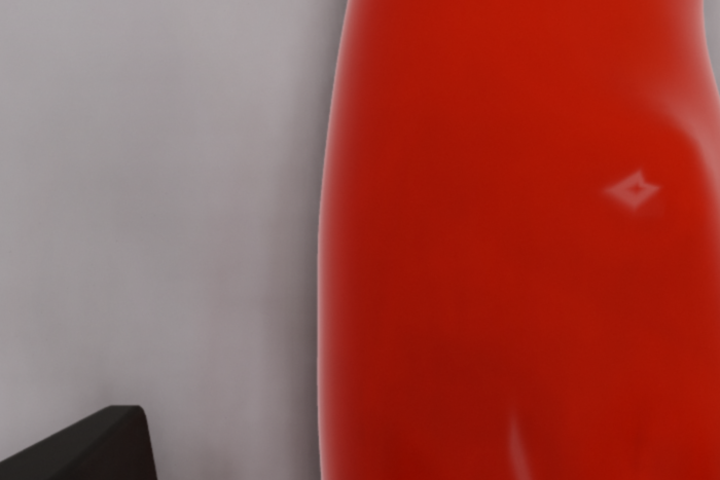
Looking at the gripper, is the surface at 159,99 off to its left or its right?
left

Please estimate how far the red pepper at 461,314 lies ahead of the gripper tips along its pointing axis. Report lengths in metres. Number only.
0.010

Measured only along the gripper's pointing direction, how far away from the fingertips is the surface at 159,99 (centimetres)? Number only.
6.9

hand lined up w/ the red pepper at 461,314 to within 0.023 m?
Yes

